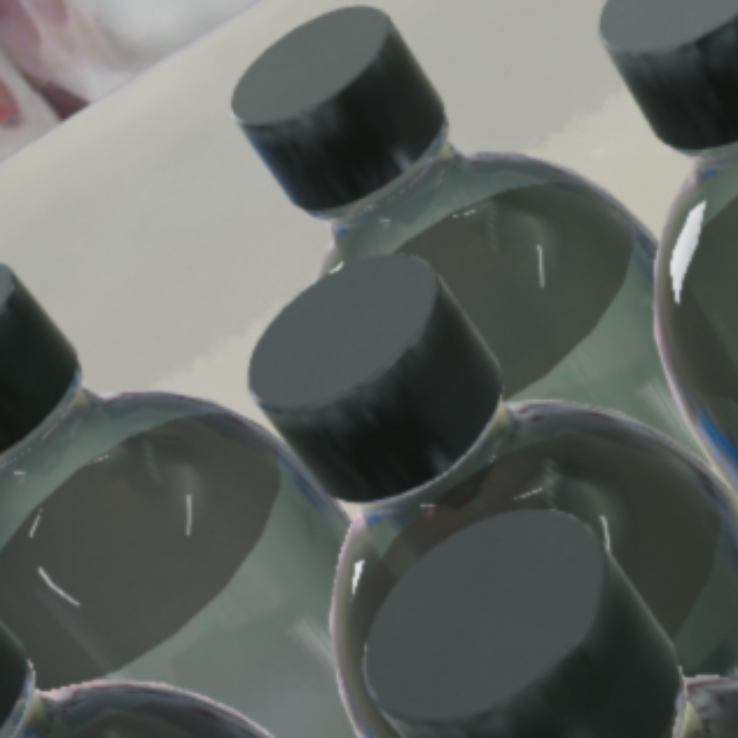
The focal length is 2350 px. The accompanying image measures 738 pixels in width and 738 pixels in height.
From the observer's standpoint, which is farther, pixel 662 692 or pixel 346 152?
pixel 346 152

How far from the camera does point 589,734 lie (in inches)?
9.01

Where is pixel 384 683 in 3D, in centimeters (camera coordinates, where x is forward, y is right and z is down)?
(23.5, 0.2, 3.1)

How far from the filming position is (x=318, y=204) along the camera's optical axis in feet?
1.15

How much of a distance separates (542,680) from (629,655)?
0.44 inches

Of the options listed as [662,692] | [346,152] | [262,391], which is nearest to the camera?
[662,692]

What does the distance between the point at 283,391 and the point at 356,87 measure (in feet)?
0.22

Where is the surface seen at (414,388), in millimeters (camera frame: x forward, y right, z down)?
(284, 6, 2)

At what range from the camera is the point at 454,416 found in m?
0.29

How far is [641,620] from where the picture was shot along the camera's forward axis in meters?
0.23

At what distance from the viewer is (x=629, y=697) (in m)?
0.23

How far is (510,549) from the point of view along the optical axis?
0.24m

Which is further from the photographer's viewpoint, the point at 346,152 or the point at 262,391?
the point at 346,152

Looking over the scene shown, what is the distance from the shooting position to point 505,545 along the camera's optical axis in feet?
0.79

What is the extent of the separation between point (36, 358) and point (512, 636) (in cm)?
13.6

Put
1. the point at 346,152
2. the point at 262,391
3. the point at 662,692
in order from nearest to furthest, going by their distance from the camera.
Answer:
the point at 662,692 < the point at 262,391 < the point at 346,152

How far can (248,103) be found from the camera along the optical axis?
0.35 metres

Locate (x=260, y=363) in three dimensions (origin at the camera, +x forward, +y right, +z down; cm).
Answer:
(29.7, -1.4, -0.1)

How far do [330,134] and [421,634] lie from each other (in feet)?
0.39

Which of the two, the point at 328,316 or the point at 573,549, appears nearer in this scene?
the point at 573,549

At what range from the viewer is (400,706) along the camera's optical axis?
23.2cm

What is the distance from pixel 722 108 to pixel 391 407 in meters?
0.06

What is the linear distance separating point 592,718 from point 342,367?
7.2cm
